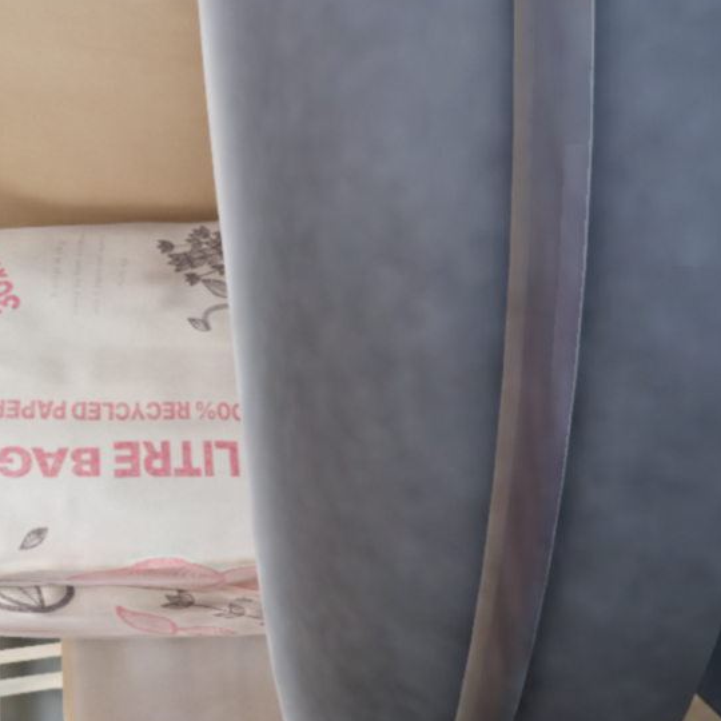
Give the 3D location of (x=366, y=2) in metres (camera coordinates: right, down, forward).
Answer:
(0.000, -0.024, 0.073)

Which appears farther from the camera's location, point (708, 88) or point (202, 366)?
point (202, 366)

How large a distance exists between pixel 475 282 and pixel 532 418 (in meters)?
0.01

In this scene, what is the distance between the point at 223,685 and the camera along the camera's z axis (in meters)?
0.96

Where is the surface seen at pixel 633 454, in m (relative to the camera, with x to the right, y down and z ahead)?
(0.019, 0.007, 0.075)

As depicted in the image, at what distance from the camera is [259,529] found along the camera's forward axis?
0.344ft

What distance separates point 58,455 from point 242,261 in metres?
0.68

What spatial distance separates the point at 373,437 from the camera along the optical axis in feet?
0.26

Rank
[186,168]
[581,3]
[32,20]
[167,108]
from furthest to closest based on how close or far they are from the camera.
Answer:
[186,168]
[167,108]
[32,20]
[581,3]

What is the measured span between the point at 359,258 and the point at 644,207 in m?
0.02

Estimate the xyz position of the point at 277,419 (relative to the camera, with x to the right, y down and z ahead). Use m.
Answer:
(-0.007, 0.005, 0.090)

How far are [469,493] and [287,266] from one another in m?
0.02

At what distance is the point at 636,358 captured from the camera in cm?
7.2

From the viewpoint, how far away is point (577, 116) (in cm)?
6.7

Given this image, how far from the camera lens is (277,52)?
80mm

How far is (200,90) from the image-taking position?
74.6 centimetres

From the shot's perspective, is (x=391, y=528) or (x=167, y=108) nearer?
(x=391, y=528)

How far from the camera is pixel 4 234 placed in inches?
32.87

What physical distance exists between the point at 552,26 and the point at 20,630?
2.806 feet

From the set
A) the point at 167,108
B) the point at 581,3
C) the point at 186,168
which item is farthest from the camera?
the point at 186,168

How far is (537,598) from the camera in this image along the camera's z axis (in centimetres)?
7.8

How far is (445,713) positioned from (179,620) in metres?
0.77

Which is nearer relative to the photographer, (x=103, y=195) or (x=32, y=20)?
(x=32, y=20)
